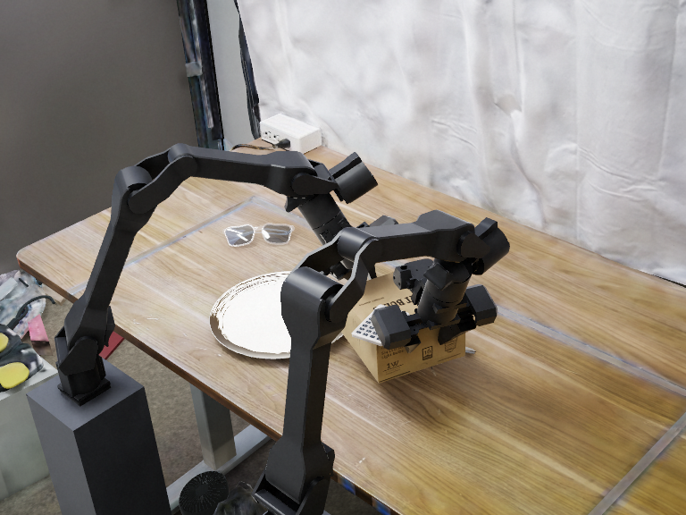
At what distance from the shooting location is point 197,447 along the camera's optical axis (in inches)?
110.54

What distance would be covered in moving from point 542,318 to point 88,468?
0.809 m

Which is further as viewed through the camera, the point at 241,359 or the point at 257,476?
the point at 257,476

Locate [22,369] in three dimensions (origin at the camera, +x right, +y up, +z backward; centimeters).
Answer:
(-82.5, -28.9, -261.7)

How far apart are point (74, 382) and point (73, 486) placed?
0.682 ft

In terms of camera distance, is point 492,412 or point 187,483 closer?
point 492,412

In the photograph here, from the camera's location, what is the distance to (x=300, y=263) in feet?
4.111

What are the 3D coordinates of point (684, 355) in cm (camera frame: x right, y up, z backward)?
(56.2, -16.1, -167.1)

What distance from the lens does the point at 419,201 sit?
7.033 feet

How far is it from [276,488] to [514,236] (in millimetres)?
842

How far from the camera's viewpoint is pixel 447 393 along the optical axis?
1.626 metres

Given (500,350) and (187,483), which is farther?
(187,483)

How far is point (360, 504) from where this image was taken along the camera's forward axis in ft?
8.515

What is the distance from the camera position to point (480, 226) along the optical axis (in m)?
1.457

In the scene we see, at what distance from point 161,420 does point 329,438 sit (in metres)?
1.455

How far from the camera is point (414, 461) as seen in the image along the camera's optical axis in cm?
150.4

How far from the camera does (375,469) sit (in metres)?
1.495

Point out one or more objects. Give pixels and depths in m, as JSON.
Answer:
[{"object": "sunglasses", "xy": [231, 235], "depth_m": 2.034}, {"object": "white power outlet box", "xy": [304, 139], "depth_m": 2.335}]
